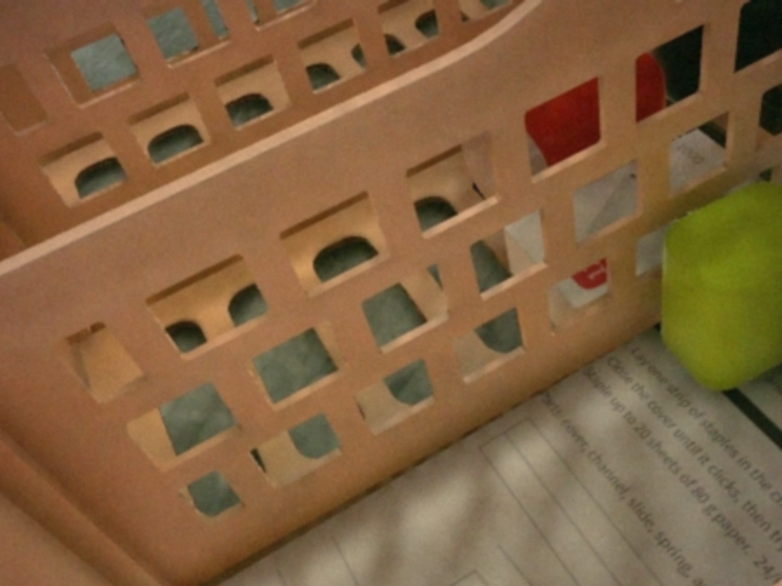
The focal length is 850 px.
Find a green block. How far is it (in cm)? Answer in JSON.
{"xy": [716, 296], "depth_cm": 14.9}
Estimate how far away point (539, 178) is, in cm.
14.0
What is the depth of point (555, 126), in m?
0.194
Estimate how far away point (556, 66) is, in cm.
12.6
